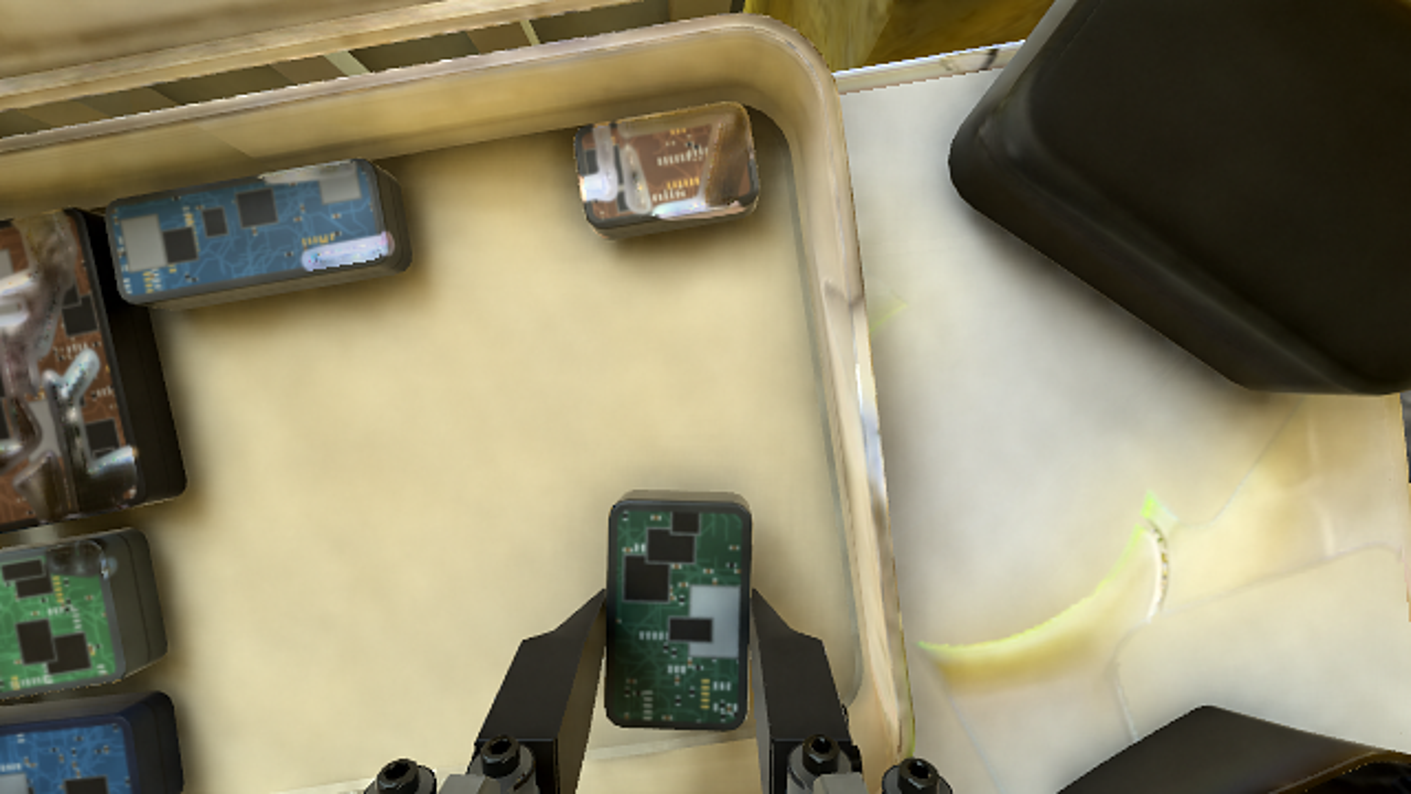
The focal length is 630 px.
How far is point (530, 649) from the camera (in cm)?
11.9
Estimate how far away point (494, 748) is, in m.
0.091
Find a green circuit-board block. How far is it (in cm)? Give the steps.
Position in the image: (684, 550)
Endpoints: (674, 729), (681, 491)
Span in the image = √((681 − 674)² + (729 − 491)²) = 238 px
Real span ≈ 5.5 cm
Distance = focal length × real span ÷ span in the image = 630 × 5.5 ÷ 238 = 14.6 cm
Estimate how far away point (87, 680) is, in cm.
17.1
